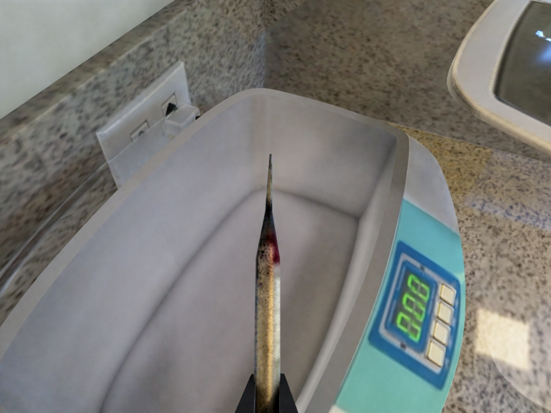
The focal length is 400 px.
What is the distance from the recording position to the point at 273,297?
0.413 ft

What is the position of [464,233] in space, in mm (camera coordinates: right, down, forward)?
(210, 30, 443)

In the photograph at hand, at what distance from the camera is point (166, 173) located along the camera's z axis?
0.881 feet

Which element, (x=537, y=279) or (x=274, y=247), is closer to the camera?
(x=274, y=247)

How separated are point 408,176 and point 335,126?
0.08 metres

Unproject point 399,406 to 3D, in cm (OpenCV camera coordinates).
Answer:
(5.7, 9.2, 18.3)

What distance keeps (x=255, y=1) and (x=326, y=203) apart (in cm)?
28.2

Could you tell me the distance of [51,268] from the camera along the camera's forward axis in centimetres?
20.6

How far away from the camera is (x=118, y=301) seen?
257 millimetres

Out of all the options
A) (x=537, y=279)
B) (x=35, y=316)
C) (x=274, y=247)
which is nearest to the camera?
(x=274, y=247)

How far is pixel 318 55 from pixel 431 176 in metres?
0.32

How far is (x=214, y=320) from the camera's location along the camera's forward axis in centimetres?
29.4

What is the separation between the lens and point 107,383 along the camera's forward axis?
0.26 meters

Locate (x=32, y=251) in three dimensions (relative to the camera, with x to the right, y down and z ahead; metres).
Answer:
(-0.170, 0.031, 0.279)

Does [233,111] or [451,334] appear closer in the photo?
[451,334]

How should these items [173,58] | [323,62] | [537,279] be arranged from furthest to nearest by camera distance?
1. [323,62]
2. [537,279]
3. [173,58]

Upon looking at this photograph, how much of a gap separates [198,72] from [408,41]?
0.845 feet

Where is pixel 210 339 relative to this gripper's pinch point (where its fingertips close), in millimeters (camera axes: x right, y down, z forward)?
(-44, 42, 155)

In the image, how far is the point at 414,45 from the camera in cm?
48.3

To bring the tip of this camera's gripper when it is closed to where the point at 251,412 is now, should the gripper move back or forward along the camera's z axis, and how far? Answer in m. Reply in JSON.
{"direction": "back", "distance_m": 0.021}

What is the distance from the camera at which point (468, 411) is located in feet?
1.06

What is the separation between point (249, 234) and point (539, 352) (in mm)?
280

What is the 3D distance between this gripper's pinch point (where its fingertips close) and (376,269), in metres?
0.11

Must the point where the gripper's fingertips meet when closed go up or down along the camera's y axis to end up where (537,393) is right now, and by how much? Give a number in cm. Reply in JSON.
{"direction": "down", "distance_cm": 10.3}

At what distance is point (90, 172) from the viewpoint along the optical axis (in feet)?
1.01

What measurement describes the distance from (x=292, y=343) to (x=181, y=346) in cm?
7.9
